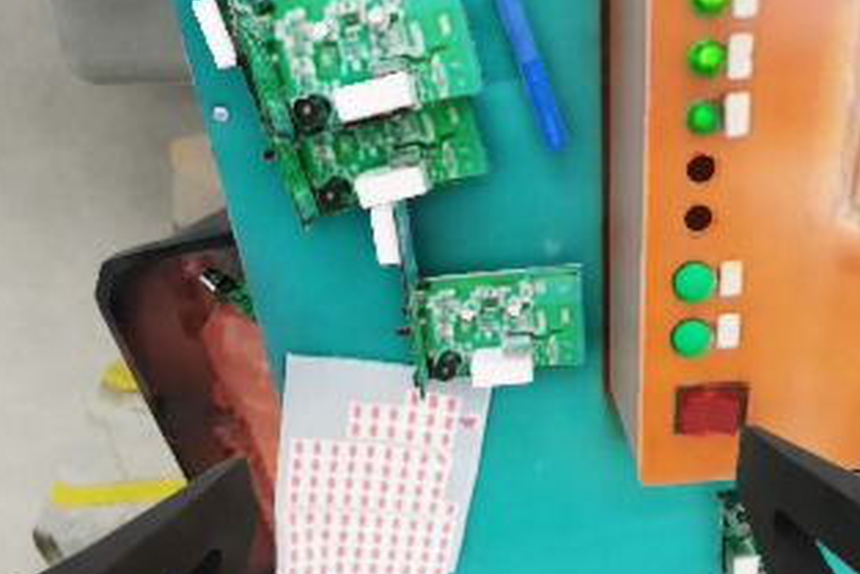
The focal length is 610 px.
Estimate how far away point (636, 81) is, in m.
0.234
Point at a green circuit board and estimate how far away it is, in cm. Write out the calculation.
Location: (528, 308)
Endpoints: (401, 303), (582, 266)
Apparent size = √((582 − 401)² + (303 − 266)²) = 185 px
Physical size ≈ 9.0 cm
Depth = focal length × physical size / apparent size = 610 × 9.0 / 185 = 29.7 cm
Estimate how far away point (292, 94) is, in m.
0.255
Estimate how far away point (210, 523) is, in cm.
9.3
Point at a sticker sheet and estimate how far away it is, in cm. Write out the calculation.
Location: (375, 481)
Endpoints: (277, 464), (466, 488)
Apparent size = √((466 − 277)² + (488 − 464)²) = 191 px
Physical size ≈ 10.8 cm
Depth = focal length × physical size / apparent size = 610 × 10.8 / 191 = 34.5 cm
